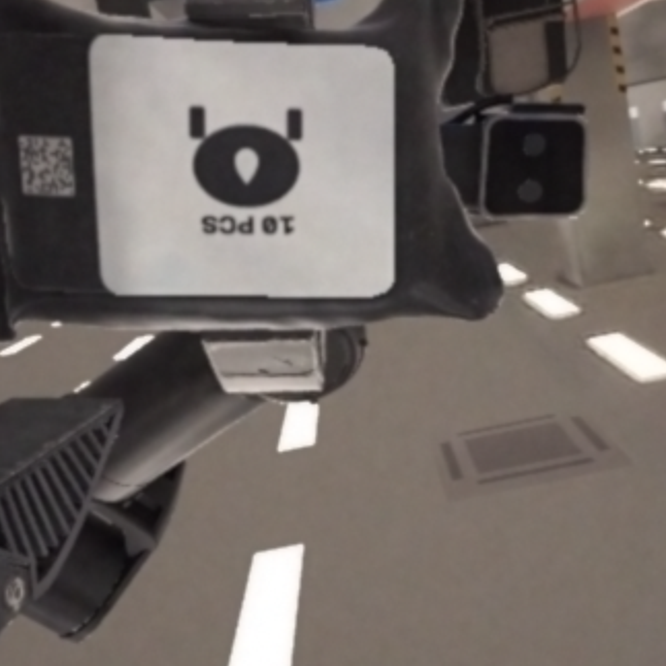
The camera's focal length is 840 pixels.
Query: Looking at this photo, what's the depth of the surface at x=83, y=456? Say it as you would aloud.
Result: one hundred sixty-eight millimetres
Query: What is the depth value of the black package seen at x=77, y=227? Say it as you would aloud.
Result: one hundred eighty-three millimetres
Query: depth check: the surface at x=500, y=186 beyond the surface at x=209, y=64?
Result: yes
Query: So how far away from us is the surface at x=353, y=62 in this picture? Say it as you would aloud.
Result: one hundred seventy-nine millimetres
